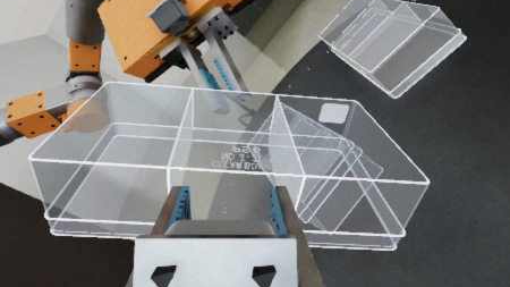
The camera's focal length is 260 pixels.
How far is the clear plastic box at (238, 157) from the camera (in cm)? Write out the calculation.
True span ≈ 20.6 cm
Endpoints: (36, 147), (416, 166)
Span in pixels = √((416 − 36)² + (166 − 147)²) = 380 px
Distance from the camera = focal length × true span / span in pixels = 260 × 20.6 / 380 = 14.1 cm
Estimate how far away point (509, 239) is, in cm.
18.5
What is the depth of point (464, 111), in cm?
25.9
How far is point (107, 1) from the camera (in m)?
0.28
